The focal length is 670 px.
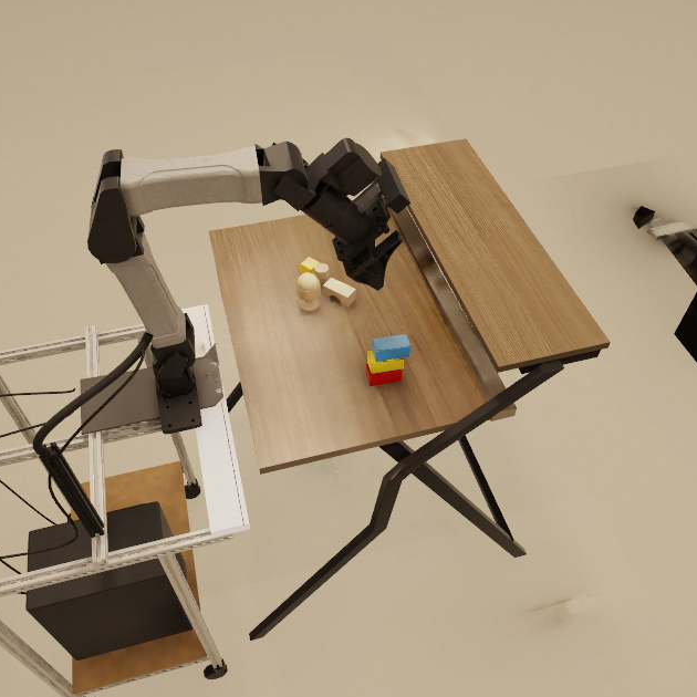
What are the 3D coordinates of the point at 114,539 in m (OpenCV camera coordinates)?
(-0.447, 0.365, 1.289)

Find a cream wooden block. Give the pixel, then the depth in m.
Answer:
[336,291], 1.339 m

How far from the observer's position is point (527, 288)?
1.196 m

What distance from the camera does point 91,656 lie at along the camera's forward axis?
142.6cm

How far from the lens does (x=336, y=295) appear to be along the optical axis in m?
1.346

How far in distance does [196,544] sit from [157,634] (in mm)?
496

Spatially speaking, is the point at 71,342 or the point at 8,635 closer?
the point at 8,635

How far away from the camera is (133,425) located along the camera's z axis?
1205 mm

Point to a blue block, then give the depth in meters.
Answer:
(386,343), 1.169 meters

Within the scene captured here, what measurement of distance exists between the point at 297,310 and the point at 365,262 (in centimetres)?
35.8

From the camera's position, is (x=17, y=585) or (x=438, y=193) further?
(x=438, y=193)

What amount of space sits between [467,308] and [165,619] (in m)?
0.883

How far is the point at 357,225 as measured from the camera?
0.997 metres

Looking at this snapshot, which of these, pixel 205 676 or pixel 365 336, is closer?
pixel 365 336

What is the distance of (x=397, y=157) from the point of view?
146.2 cm

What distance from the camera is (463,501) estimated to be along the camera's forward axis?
1417mm

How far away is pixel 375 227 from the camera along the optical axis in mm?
1003

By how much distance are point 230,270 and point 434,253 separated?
0.437 m

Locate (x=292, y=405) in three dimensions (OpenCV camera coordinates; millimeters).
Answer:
(-99, 101, 1192)
